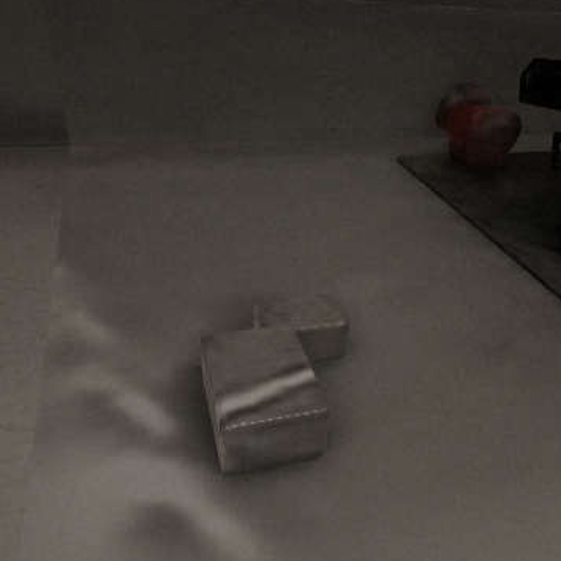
Measured point to point, the small grey block seen at column 293, row 419 and point column 368, row 258 are 5.9 in apart.
The actual distance between point column 373, row 10 and point column 210, row 508 is close to 15.2 in.
The camera depth at the small grey block seen at column 293, row 419 is 6.2 in.
Measured from the camera, point column 41, row 92 is 15.2 in away.
The depth of point column 368, row 258 is 11.3 in.
For point column 108, row 558 versus point column 296, row 454, the deeper object is point column 296, row 454.
The 3D distance between point column 108, row 558 and point column 41, row 92 comes to 13.4 in.
